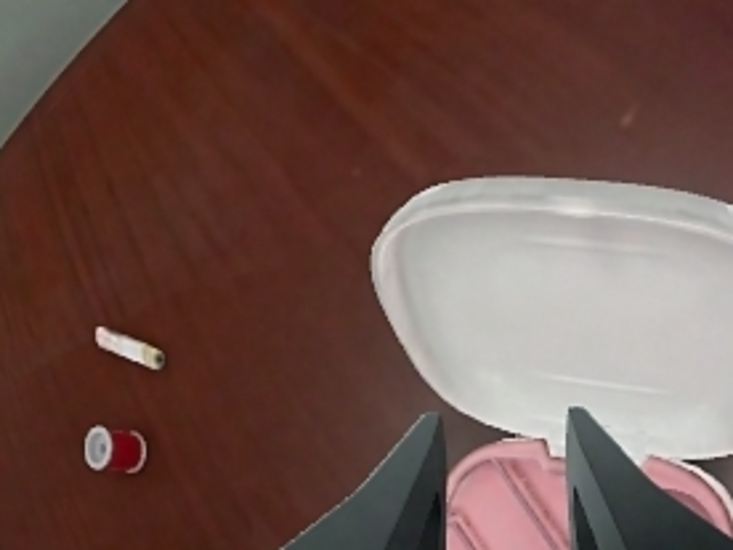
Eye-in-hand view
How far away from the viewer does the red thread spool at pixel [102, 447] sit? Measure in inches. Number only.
12.7
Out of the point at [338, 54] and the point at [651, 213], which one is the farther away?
point at [338, 54]
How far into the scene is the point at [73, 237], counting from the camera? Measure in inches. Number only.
16.7
